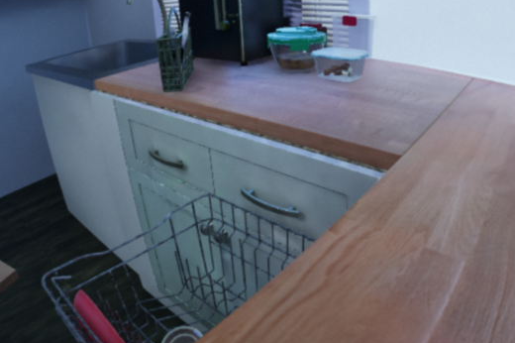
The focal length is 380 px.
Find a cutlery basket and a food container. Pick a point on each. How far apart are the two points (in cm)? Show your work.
Cutlery basket: pixel (160, 47), depth ~ 91.8 cm
Food container: pixel (339, 67), depth ~ 91.5 cm
Gap across the image ~ 45.0 cm
Depth gap = 91.8 - 91.5 = 0.3 cm
Total distance = sqrt(gap across the image**2 + depth gap**2) = sqrt(45.0**2 + 0.3**2) = 45.0 cm
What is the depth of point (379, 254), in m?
0.352
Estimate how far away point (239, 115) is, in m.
0.756
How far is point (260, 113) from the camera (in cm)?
74.8
